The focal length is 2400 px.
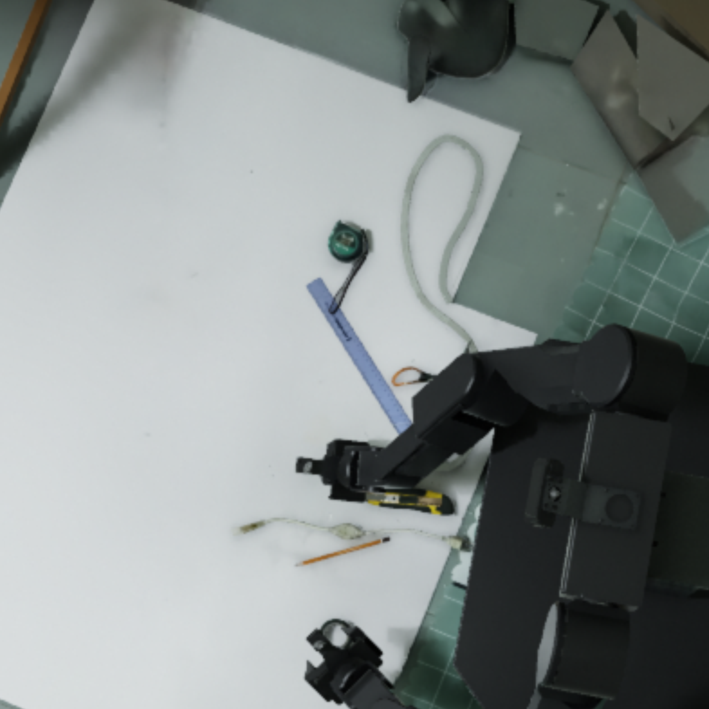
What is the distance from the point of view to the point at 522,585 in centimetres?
381.7

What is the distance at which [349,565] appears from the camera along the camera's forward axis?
407.4 centimetres

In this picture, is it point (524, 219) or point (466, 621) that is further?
point (524, 219)

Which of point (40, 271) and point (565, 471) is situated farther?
point (40, 271)

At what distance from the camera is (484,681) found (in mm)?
3797

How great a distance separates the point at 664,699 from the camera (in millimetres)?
3778

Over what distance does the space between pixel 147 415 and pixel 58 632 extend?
399 millimetres

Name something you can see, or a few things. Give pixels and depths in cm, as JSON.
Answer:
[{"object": "long curved strip", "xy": [410, 269], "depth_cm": 414.1}, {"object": "blue ruler", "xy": [372, 374], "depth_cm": 412.0}]

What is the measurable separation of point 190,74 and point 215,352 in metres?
0.497

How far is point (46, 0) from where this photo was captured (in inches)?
166.08

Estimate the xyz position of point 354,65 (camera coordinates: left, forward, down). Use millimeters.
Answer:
(0, 4212, -505)

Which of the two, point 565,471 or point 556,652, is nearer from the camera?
point 556,652

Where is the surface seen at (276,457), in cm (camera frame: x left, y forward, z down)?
(13.3, 410.9, 17.6)

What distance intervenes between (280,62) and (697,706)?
1335mm

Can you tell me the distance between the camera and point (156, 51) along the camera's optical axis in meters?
4.232

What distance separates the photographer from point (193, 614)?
4075 millimetres

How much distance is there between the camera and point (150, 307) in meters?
4.161

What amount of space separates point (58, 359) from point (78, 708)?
0.599 meters
